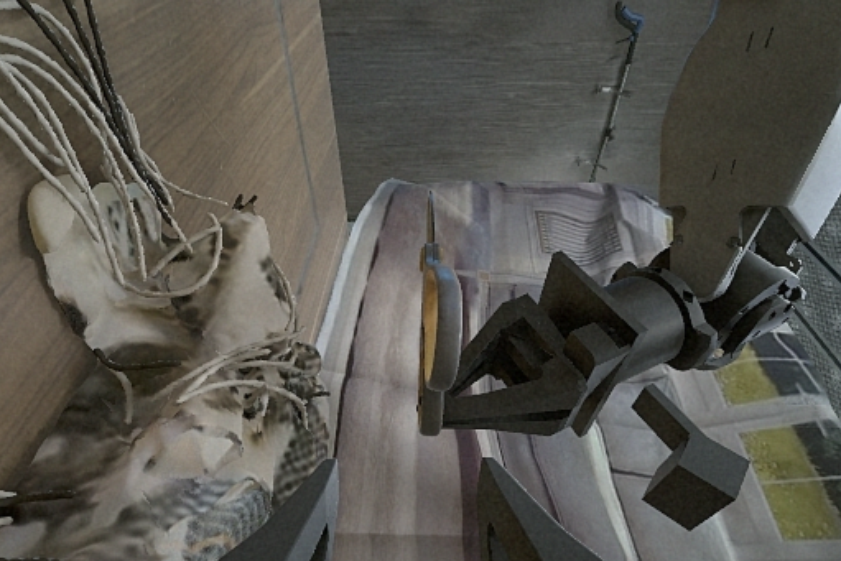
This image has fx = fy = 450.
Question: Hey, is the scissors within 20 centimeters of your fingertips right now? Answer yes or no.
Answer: Yes

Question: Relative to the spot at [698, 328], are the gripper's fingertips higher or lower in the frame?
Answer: Lower

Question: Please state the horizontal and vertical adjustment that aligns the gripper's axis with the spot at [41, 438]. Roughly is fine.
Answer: Left by 17 centimeters, then down by 6 centimeters

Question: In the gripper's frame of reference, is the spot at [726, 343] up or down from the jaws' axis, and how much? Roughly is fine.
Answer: Down by 5 centimeters

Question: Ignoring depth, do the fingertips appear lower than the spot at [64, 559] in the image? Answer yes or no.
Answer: No

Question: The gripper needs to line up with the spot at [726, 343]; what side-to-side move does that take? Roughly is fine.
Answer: Right by 20 centimeters

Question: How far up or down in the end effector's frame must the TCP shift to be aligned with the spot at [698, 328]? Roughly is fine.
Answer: Down by 3 centimeters

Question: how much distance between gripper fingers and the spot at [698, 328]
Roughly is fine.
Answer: Roughly 22 centimeters

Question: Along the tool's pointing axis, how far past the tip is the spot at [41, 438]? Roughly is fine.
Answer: Roughly 8 centimeters

